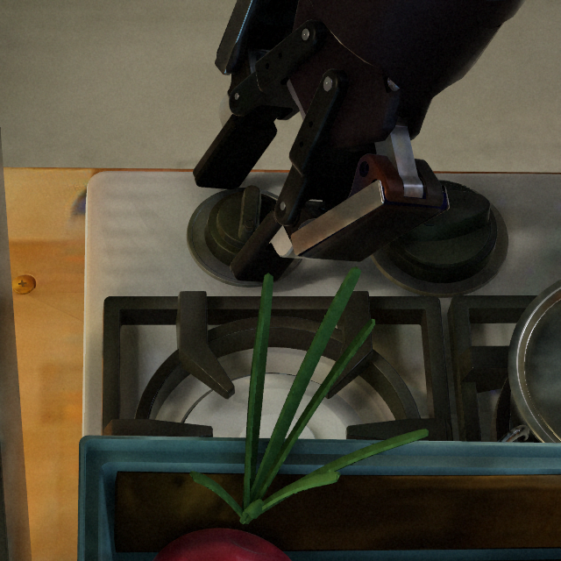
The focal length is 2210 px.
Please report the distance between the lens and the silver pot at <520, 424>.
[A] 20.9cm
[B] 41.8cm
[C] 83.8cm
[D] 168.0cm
[C] 83.8cm

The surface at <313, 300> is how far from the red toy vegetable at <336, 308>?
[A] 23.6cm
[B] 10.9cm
[A] 23.6cm

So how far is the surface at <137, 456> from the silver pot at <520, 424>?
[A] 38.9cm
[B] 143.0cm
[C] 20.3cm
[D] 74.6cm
[C] 20.3cm

